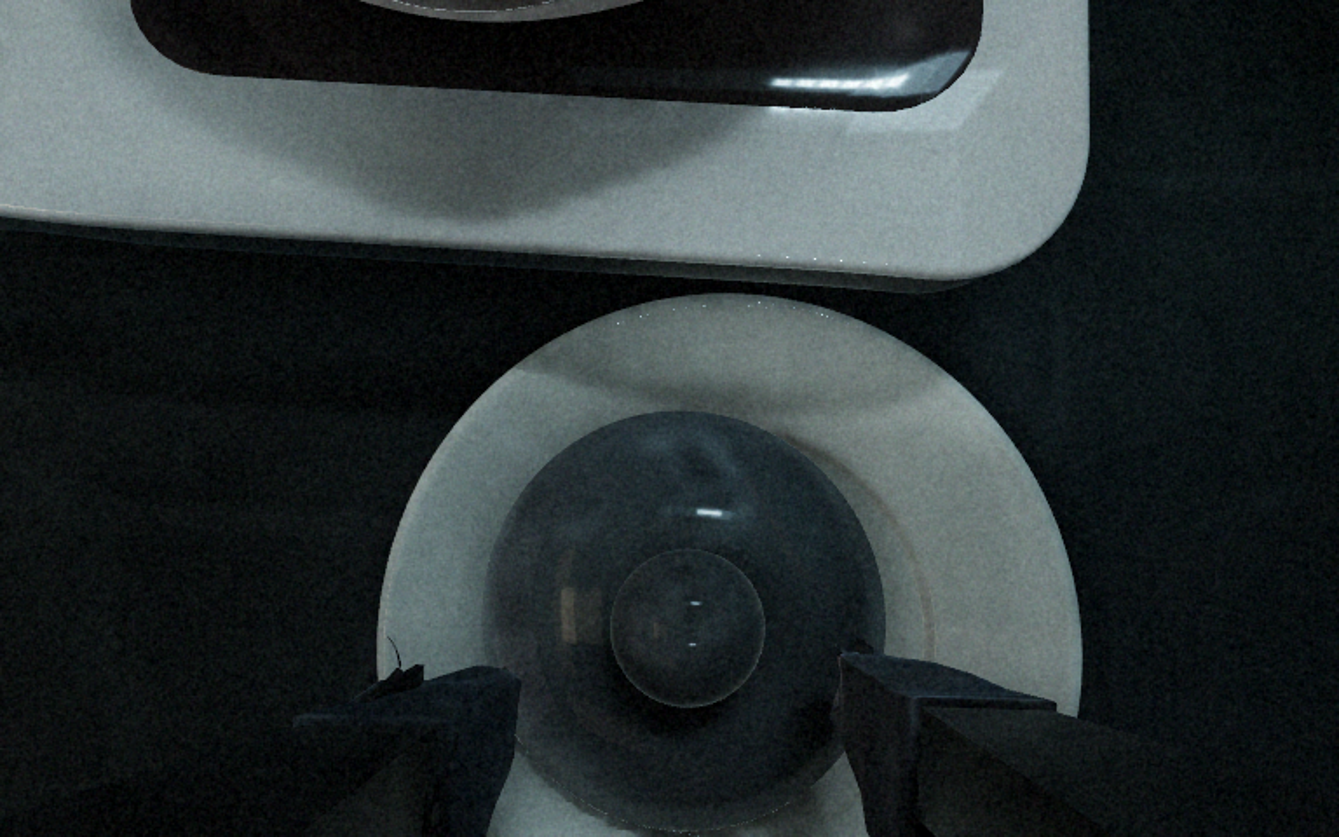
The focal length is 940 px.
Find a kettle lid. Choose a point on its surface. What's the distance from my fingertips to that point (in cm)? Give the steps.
Where the fingertips would meet: pixel (677, 657), depth ≈ 11.6 cm
Kettle lid: pixel (623, 630), depth ≈ 11.5 cm
Forward = object depth − fingertip depth = 11.5 − 11.6 = -0.1 cm
Right of the fingertips ≈ -0.7 cm
Down from the fingertips ≈ -0.4 cm
Straight-line distance = √(forward² + right² + down²) = √((-0.1)² + (-0.7)² + (-0.4)²) = 0.8 cm
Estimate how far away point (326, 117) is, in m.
0.122
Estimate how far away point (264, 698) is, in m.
0.143
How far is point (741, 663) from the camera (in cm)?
11.4
